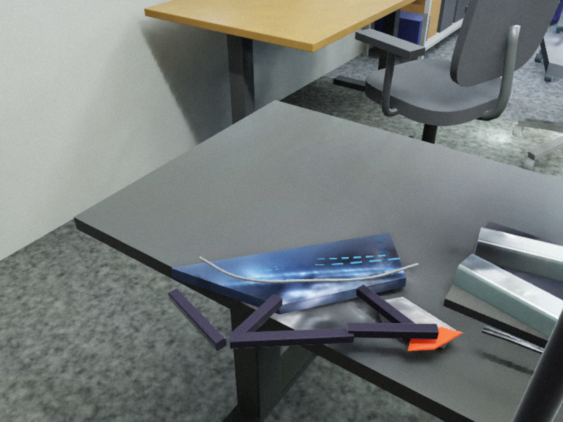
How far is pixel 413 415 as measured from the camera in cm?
141.4

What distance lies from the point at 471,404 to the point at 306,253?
0.984 feet

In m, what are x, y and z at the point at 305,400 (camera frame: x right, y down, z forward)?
(0.065, 0.513, 1.453)

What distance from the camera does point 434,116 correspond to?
6.064 ft

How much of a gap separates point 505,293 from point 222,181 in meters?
0.527

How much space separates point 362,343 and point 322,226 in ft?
0.822

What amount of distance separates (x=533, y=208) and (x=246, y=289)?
527mm

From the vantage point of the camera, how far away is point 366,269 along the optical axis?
0.757 m

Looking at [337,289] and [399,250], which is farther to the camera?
[399,250]

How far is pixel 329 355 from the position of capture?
67.9 cm

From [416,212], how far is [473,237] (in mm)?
104

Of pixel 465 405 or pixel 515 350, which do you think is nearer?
pixel 465 405

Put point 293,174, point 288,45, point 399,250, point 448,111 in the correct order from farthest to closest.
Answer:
point 448,111, point 288,45, point 293,174, point 399,250

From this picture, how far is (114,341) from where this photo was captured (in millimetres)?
1626

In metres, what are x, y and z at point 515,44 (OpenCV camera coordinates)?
(0.758, -0.540, 1.736)

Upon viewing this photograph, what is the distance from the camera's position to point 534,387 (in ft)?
1.428

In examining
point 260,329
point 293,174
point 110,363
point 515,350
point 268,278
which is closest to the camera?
point 515,350

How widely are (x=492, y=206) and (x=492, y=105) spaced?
1138 mm

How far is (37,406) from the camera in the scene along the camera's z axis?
144.3 cm

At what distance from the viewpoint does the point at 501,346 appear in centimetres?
67.1

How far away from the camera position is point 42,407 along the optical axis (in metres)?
1.439

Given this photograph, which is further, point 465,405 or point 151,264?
point 151,264

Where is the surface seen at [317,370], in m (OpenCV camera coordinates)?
(0.104, 0.456, 1.534)
